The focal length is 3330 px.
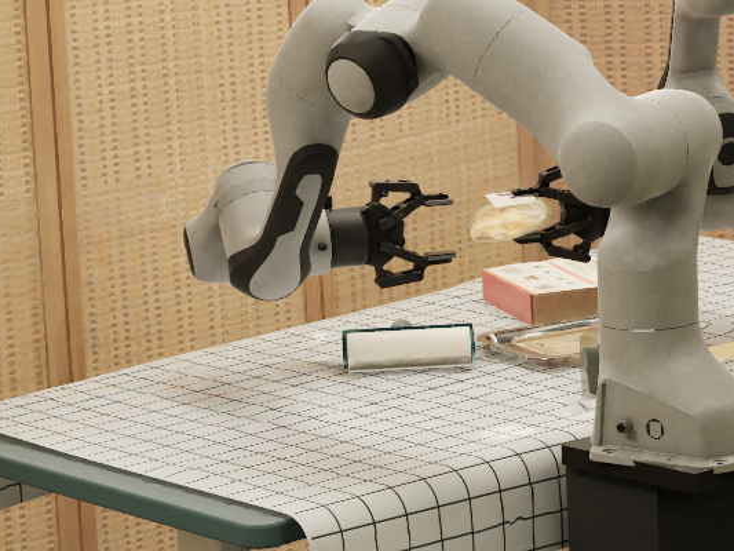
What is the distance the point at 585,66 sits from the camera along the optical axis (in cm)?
362.7

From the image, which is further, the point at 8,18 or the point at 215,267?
the point at 8,18

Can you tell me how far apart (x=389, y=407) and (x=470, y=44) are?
0.531m

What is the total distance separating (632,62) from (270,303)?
0.796 metres

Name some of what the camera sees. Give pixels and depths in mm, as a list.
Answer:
- pastry bag (499,214): 4217 mm
- lint roller (405,350): 4164 mm

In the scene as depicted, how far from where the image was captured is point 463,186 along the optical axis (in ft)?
17.004

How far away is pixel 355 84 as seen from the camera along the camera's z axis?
3.724 meters

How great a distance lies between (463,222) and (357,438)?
1.373 metres

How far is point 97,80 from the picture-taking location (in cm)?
456.8

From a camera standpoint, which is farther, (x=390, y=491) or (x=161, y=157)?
(x=161, y=157)

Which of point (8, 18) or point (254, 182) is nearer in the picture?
point (254, 182)

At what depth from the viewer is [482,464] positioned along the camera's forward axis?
3.726 metres

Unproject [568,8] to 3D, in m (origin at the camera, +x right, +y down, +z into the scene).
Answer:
(0.318, -0.421, 5.267)

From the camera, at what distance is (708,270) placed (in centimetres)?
470.4

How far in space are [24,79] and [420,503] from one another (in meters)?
1.111

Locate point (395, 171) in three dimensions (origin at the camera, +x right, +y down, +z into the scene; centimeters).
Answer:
(4.4, -15.8, 505.2)

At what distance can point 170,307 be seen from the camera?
471.4cm

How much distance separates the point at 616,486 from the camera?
12.025 ft
